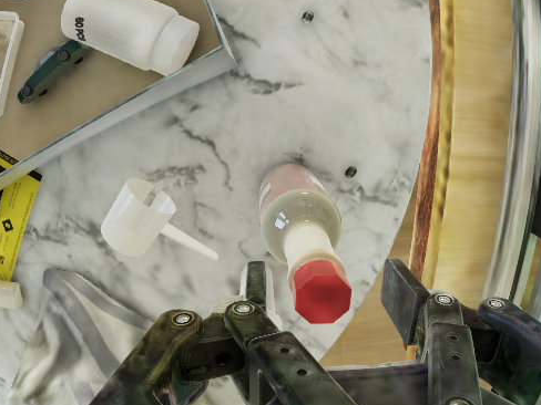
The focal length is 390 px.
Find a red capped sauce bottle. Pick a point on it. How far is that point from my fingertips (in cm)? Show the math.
Where the fingertips would meet: at (322, 276), depth ≈ 16.9 cm
Red capped sauce bottle: at (310, 214), depth ≈ 21.6 cm
Forward = object depth - fingertip depth = 21.6 - 16.9 = 4.7 cm
Right of the fingertips ≈ 0.1 cm
Down from the fingertips ≈ -3.0 cm
Straight-line distance = √(forward² + right² + down²) = √(4.7² + 0.1² + (-3.0)²) = 5.6 cm
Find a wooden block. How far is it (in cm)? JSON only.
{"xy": [8, 289], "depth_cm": 33.1}
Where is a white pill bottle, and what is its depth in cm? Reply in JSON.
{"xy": [124, 10], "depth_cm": 22.1}
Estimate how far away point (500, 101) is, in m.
0.316
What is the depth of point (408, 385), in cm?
8.5
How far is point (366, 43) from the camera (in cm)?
27.7
